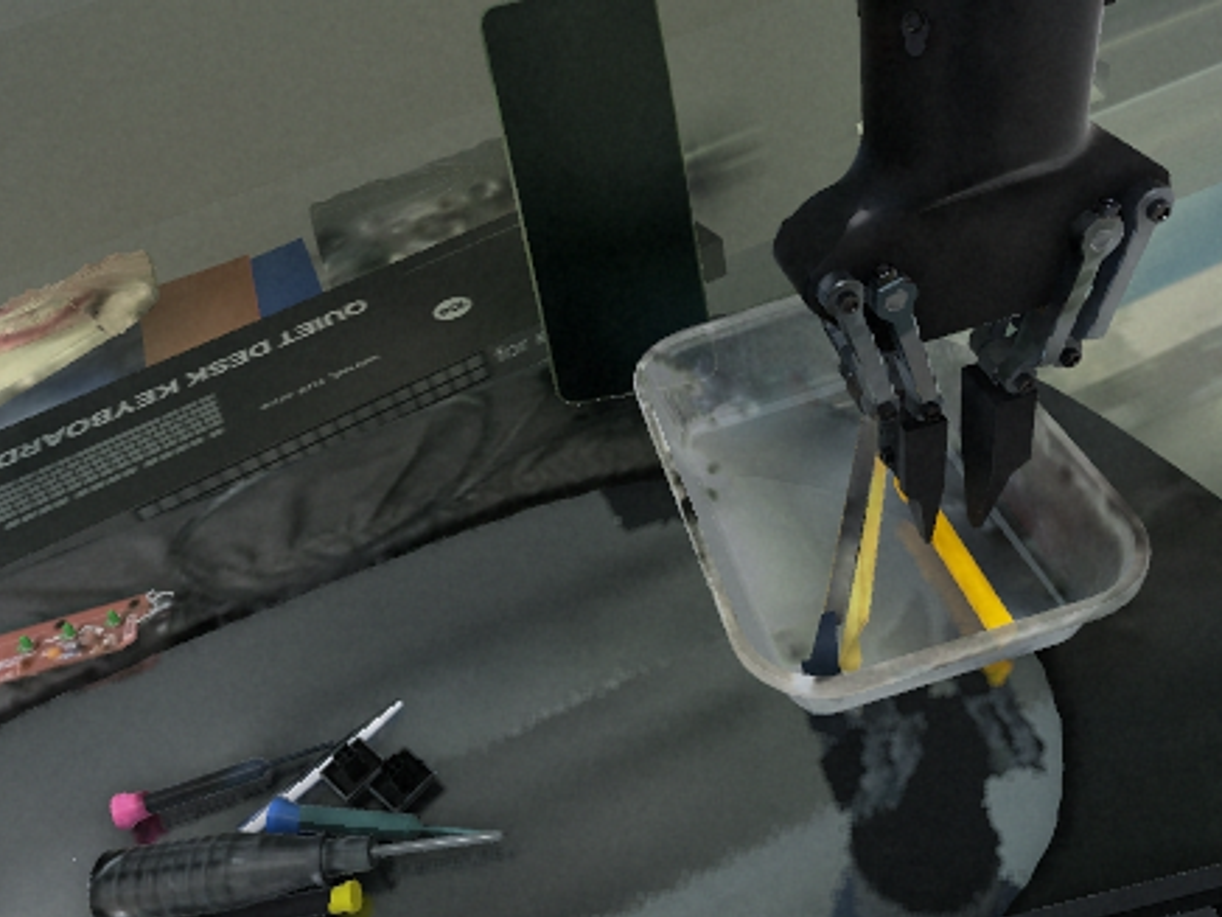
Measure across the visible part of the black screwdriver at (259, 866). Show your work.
Actual size: about 12.2 cm
Opposite edges: (86, 892), (501, 830)
Size in pixels = sqrt((501 - 86)^2 + (892 - 830)^2) = 420 px
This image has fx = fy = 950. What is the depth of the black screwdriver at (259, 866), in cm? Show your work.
Distance from the camera = focal length * actual size / size in pixels = 950 * 12.2 / 420 = 27.6 cm
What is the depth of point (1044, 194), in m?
0.22
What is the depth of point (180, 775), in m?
0.32
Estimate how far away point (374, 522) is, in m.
0.39
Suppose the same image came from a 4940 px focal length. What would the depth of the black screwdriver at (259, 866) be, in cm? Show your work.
Distance from the camera = focal length * actual size / size in pixels = 4940 * 12.2 / 420 = 143.5 cm
